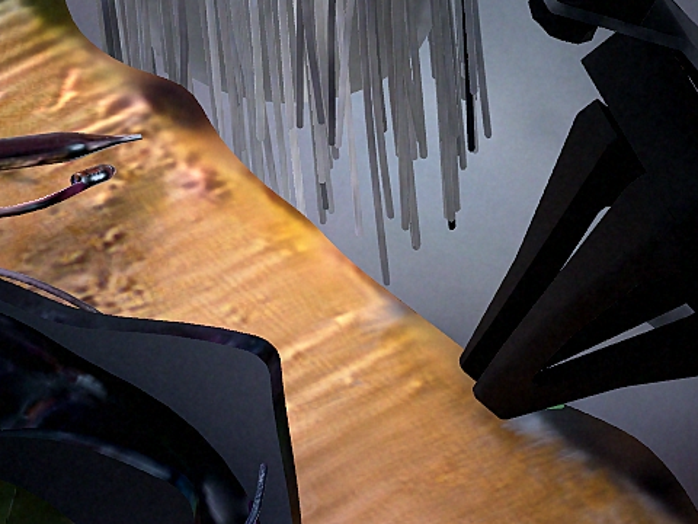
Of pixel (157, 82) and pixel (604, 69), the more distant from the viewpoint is pixel (157, 82).
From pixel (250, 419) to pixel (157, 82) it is 29.4 cm.
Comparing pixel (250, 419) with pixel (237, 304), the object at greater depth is pixel (237, 304).
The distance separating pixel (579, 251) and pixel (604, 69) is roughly 5.1 cm.
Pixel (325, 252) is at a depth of 81.4 cm.
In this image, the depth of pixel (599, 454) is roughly 74.5 cm.
